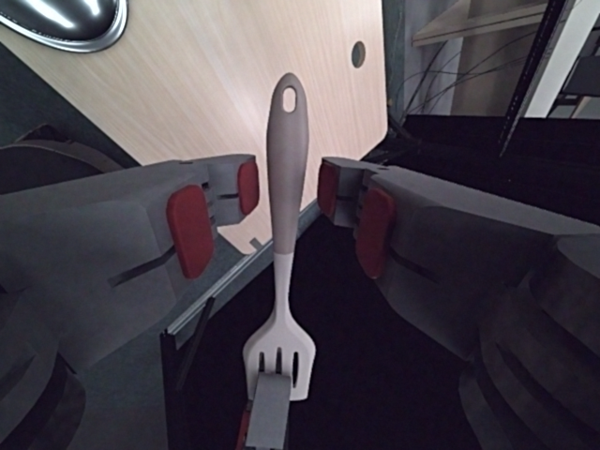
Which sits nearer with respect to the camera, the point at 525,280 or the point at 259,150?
the point at 525,280

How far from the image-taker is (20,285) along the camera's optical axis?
0.033m

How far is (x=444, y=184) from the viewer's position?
0.213 feet

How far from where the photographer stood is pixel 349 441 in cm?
81.4

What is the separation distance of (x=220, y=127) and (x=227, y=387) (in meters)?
1.412

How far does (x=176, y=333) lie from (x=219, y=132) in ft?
5.011

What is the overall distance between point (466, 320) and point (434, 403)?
3.874 ft

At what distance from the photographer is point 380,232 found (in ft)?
0.203

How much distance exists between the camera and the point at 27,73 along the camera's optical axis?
584 millimetres

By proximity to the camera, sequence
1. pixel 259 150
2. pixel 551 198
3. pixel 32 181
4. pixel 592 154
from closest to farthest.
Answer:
pixel 259 150 < pixel 32 181 < pixel 592 154 < pixel 551 198

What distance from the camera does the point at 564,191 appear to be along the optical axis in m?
1.003

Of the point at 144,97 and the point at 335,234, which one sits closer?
the point at 144,97

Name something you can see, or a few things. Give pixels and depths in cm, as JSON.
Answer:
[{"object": "slotted spatula", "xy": [281, 128], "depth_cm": 11.0}]

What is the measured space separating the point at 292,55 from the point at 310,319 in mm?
1232

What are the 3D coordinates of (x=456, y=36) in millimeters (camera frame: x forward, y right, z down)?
(1205, 983, -1190)

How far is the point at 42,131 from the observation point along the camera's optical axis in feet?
1.888

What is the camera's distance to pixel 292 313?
1234mm

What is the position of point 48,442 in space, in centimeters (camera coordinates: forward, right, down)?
(3.1, -4.1, 3.5)
